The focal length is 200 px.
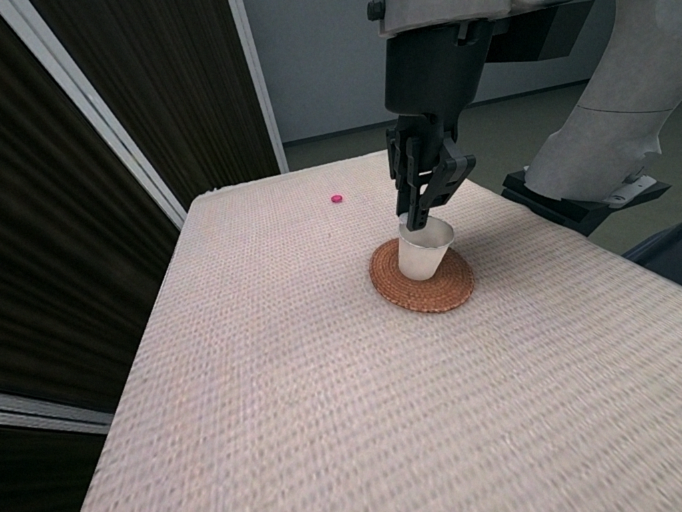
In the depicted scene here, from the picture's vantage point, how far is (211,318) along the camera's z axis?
0.304 metres

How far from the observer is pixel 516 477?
6.64 inches

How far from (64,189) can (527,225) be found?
974 mm

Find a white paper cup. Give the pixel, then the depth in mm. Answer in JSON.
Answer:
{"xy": [427, 258], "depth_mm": 267}

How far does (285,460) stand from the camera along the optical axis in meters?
0.189

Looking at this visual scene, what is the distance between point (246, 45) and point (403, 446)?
3.877 feet

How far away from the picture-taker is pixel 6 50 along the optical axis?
35.4 cm

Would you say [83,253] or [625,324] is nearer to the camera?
[625,324]

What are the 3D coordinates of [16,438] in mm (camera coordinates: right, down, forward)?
(-772, 434, 483)

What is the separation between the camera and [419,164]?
0.198 metres

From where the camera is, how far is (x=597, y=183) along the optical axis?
36.0 cm

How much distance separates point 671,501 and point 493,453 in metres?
0.118

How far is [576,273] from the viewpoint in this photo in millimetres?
299

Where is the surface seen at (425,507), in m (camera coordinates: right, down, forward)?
(0.068, 0.201, 0.162)

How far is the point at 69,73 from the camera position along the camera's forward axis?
40.7 centimetres

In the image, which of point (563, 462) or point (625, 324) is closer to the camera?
point (563, 462)

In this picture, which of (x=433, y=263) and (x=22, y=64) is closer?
(x=433, y=263)

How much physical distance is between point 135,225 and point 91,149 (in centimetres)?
18.8

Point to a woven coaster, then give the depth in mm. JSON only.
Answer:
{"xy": [458, 275], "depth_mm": 308}
